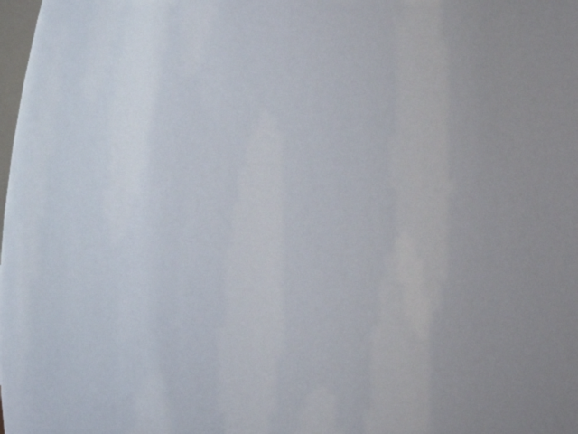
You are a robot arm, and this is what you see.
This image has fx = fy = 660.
* **distance camera to the point at (270, 396):** 46 millimeters
* **viewer distance to the point at (8, 101):** 330 millimeters
* **the point at (481, 341) camera range:** 46 millimeters
* **the point at (342, 283) depth:** 43 millimeters
* **measured depth of the point at (143, 57):** 43 millimeters
* **the point at (532, 133) distance from lens:** 44 millimeters
* **the point at (49, 40) z distance from camera:** 51 millimeters
